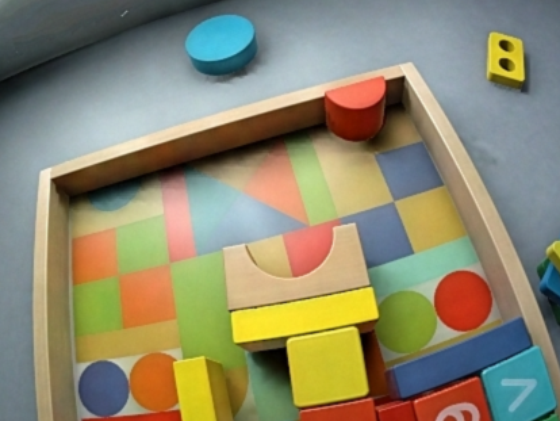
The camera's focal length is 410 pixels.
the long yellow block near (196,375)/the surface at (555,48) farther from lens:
surface at (555,48)
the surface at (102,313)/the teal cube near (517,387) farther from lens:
surface at (102,313)
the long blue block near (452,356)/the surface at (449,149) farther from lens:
surface at (449,149)
